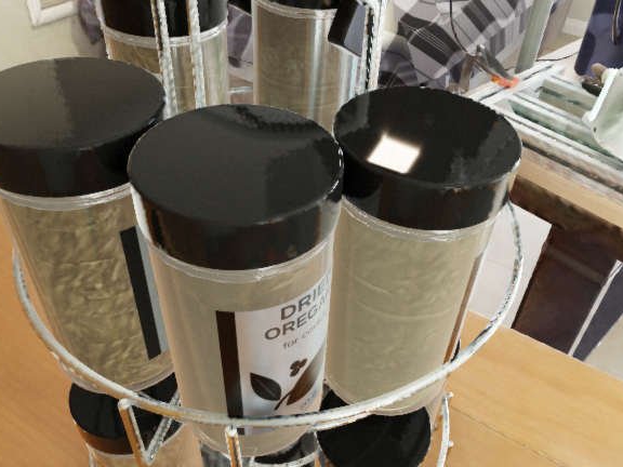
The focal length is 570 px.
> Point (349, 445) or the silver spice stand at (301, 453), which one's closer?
point (349, 445)
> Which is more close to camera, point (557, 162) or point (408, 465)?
point (408, 465)
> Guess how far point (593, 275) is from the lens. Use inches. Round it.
33
